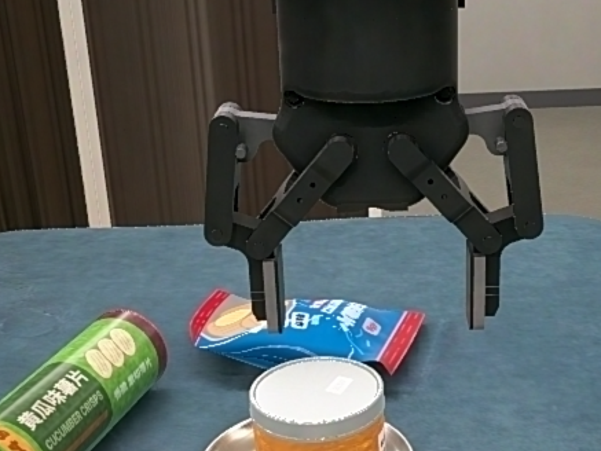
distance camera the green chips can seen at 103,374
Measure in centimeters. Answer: 69.0
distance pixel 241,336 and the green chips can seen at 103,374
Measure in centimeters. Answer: 12.0
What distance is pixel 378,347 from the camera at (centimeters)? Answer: 77.0
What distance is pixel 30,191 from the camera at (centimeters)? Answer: 144.9
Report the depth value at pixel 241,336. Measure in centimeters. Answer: 76.9
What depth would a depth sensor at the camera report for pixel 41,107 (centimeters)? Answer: 145.5
